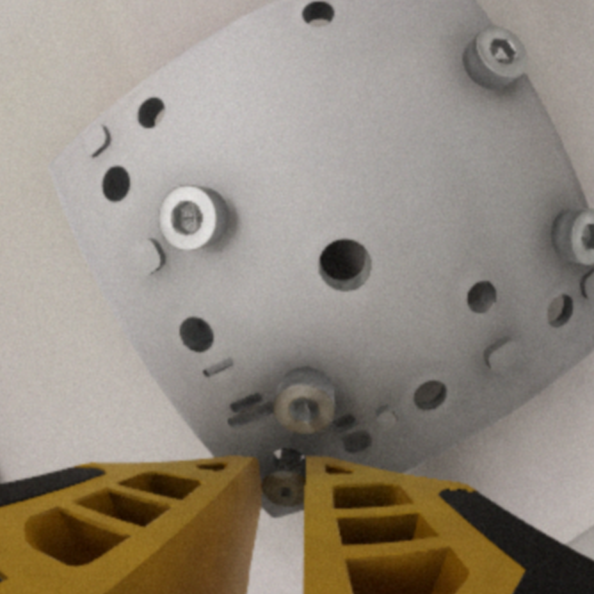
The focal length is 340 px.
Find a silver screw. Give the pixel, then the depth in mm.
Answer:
(285,482), 69 mm

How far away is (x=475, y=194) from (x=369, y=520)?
64mm

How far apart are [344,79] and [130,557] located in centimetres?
8.4

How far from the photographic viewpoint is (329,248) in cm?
10.9

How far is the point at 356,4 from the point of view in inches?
2.18

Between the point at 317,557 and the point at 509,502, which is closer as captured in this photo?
the point at 317,557

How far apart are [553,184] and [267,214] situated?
0.067m

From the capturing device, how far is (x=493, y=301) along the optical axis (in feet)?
0.229

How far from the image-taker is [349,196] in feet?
0.219

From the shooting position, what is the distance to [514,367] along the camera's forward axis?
0.073 m

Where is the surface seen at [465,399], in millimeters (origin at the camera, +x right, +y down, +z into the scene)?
(40, 27, 76)

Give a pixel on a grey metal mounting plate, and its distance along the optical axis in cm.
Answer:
(449, 150), 6.2 cm

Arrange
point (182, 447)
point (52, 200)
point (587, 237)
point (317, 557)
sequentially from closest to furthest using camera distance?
point (317, 557), point (587, 237), point (52, 200), point (182, 447)

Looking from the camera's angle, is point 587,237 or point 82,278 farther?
point 82,278

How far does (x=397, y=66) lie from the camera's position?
59 millimetres

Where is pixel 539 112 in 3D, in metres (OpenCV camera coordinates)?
(0.056, -0.041, 0.057)

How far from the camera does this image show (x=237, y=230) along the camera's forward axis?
0.231 feet

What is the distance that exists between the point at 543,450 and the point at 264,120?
0.177 m

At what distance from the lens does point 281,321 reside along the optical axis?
74mm
